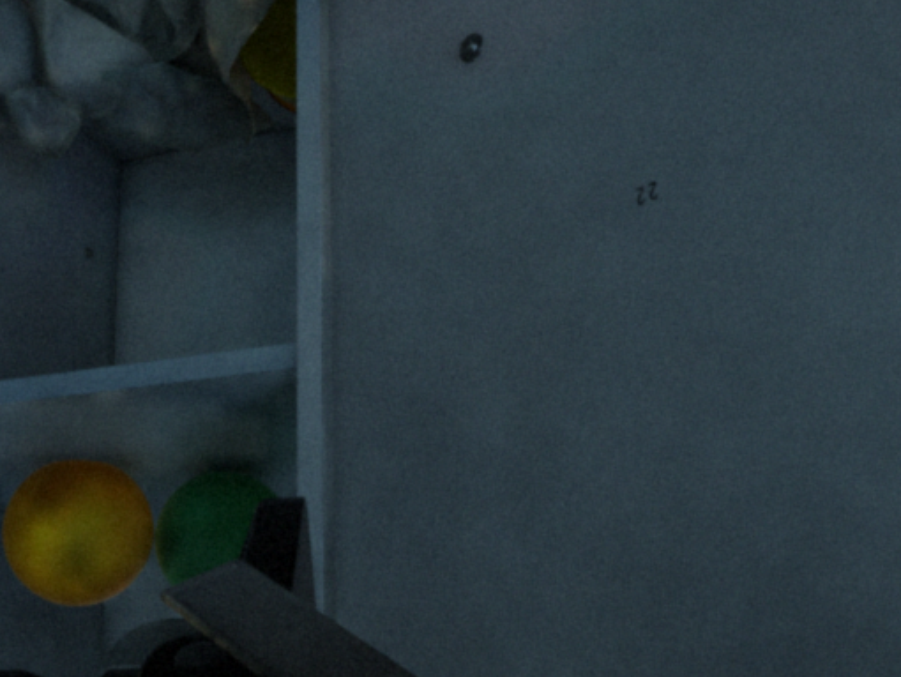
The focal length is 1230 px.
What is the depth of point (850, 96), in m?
0.277
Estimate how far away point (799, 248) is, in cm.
28.0
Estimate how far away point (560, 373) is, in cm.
32.7
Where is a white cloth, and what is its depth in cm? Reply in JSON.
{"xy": [170, 38], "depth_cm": 59.9}
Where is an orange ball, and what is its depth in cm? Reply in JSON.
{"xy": [75, 508], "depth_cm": 51.1}
